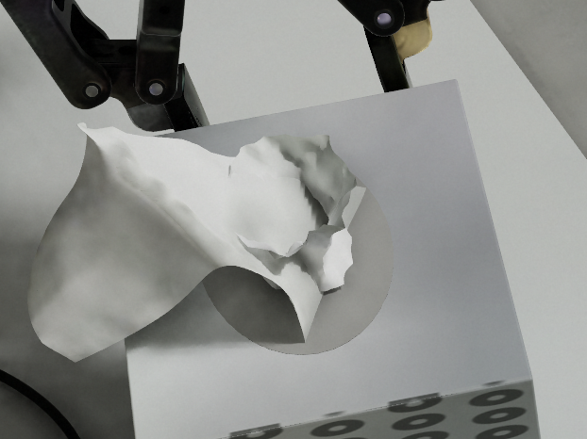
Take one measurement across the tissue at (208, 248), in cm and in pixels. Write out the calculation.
Physical size ≈ 8.7 cm
Opposite edges: (40, 240), (351, 256)
Size in the image = sqrt((351 - 40)^2 + (256 - 240)^2) = 311 px
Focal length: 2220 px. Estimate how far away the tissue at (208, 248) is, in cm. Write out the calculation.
Depth = focal length * physical size / size in the image = 2220 * 8.7 / 311 = 62.1 cm
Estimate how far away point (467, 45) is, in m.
0.846
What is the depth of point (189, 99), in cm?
67.6
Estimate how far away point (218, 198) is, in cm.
60.5
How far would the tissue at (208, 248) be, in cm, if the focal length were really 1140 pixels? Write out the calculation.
Depth = focal length * physical size / size in the image = 1140 * 8.7 / 311 = 31.9 cm
